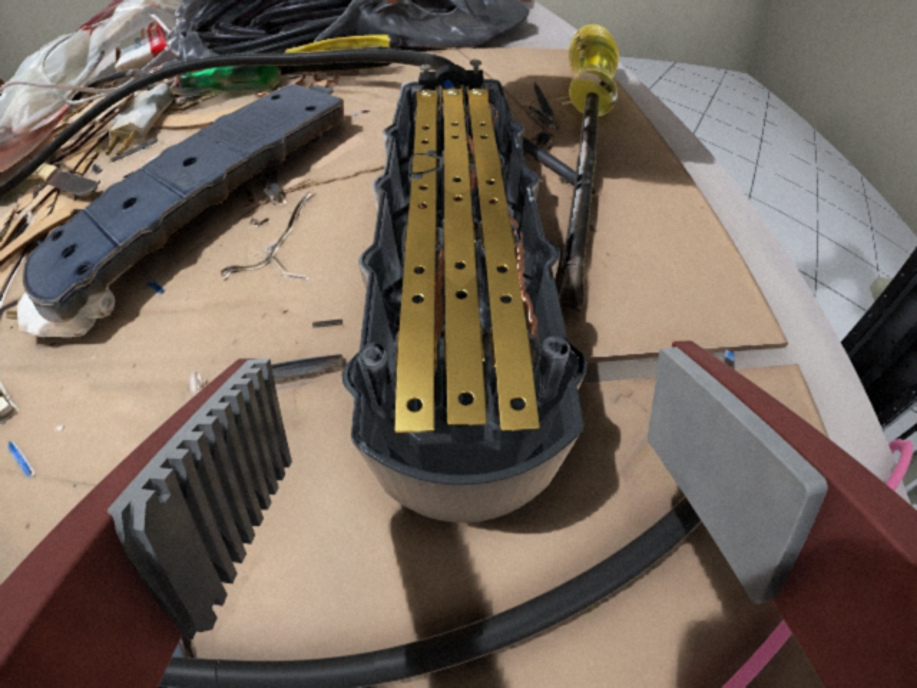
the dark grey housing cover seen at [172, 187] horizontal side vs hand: left
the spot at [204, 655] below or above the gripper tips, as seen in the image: below
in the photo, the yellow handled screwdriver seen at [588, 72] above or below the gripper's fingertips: above
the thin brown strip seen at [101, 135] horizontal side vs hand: left
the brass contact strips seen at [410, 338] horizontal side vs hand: left
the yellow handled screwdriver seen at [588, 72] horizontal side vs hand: right
